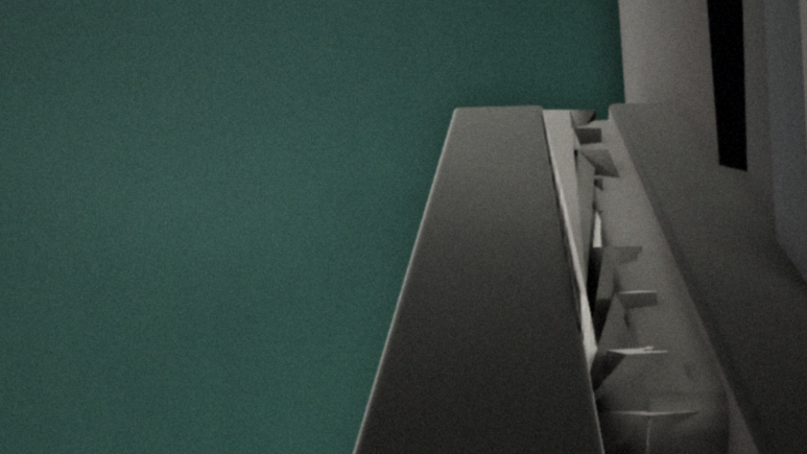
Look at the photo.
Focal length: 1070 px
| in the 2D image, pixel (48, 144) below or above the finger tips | above |
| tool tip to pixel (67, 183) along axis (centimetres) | 2.8 |
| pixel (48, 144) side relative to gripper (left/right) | left |
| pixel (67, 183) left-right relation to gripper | left |
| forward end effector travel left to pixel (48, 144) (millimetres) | 30 |
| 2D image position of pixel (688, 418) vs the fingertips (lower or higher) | lower |
